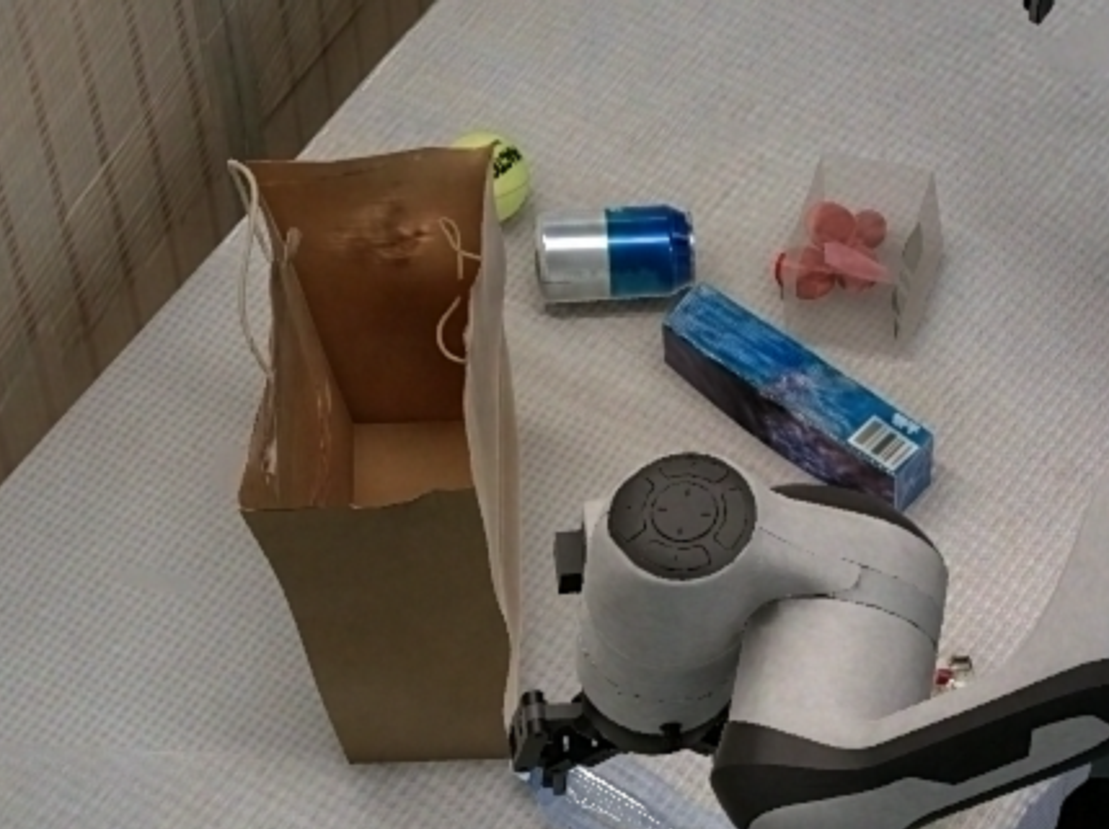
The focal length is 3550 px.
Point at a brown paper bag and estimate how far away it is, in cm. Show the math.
Location: (347, 429)
Endpoints: (369, 155), (387, 761)
Size in the image = √((387 - 369)² + (761 - 155)²) = 606 px
Real size ≈ 38.2 cm
Distance = focal length · real size / size in the image = 3550 · 38.2 / 606 = 223.8 cm
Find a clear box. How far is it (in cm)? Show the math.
Location: (846, 215)
Endpoints: (843, 348), (875, 160)
Size in the image = √((875 - 843)² + (348 - 160)²) = 191 px
Real size ≈ 13.2 cm
Distance = focal length · real size / size in the image = 3550 · 13.2 / 191 = 245.3 cm
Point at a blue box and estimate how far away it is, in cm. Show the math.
Location: (887, 450)
Endpoints: (667, 316), (924, 490)
Size in the image = √((924 - 667)² + (490 - 316)²) = 310 px
Real size ≈ 21.5 cm
Distance = focal length · real size / size in the image = 3550 · 21.5 / 310 = 246.2 cm
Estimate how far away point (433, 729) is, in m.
2.234
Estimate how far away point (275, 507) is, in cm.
209.5
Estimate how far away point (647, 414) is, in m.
2.435
